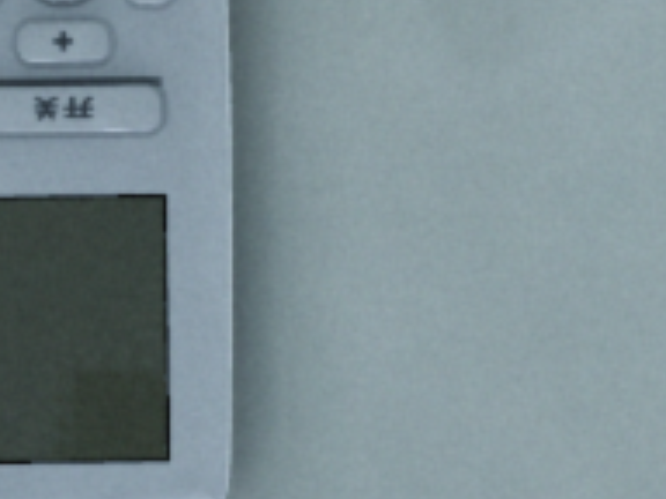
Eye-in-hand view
> camera to the white remote located at (x=15, y=372) distance pls
(Unit: millimetres)
168mm
> Q: distance between point (x=130, y=164) and the white remote located at (x=15, y=372)? (Unit: millimetres)
36mm
> Estimate, in the real 3D scene, the distance from point (x=223, y=476) to point (x=109, y=351). (Unit: millimetres)
26mm
> depth from camera for point (x=109, y=351)
(Unit: millimetres)
169mm
> Please tell me the depth of point (x=130, y=164) as seen from the camera. (Unit: millimetres)
169mm
> Estimate, in the real 3D scene, the distance from point (x=202, y=237) to point (x=147, y=427). (Unit: millimetres)
30mm
> Tell me the distance from the viewpoint to point (x=147, y=427). (Unit: millimetres)
169mm
